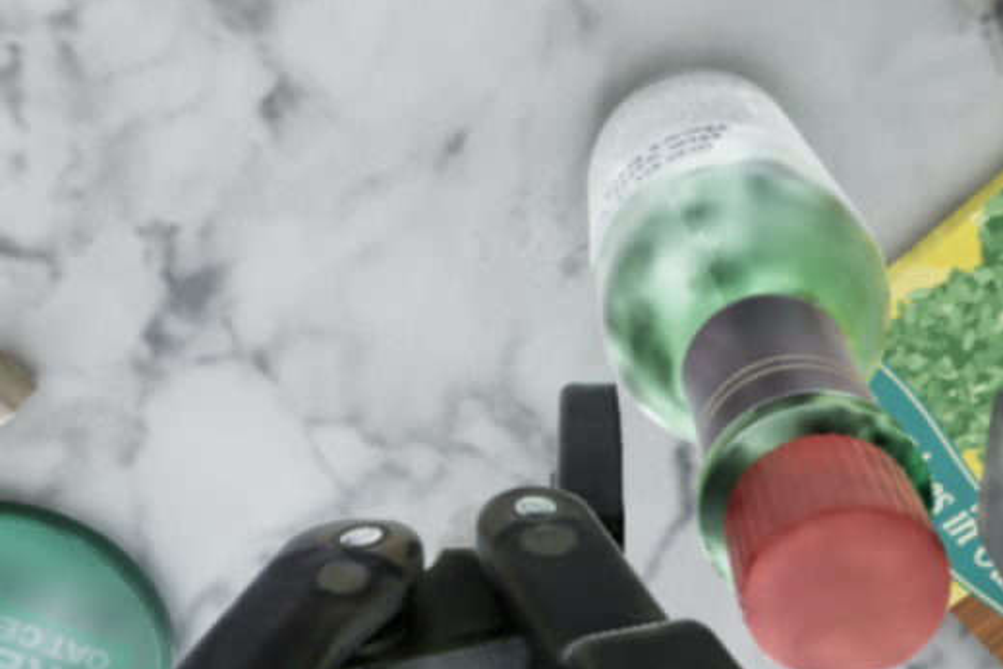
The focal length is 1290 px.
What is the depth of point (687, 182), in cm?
20.7
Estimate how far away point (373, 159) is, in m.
0.297
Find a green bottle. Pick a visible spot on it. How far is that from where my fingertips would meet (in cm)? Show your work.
Where the fingertips would meet: at (792, 443), depth: about 17.1 cm
Green bottle: at (735, 306), depth: about 18.6 cm
Forward = object depth - fingertip depth = 18.6 - 17.1 = 1.5 cm
Right of the fingertips: about -0.6 cm
Down from the fingertips: about -1.8 cm
Distance = sqrt(forward^2 + right^2 + down^2) = sqrt(1.5^2 + (-0.6)^2 + (-1.8)^2) = 2.4 cm
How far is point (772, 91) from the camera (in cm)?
29.5
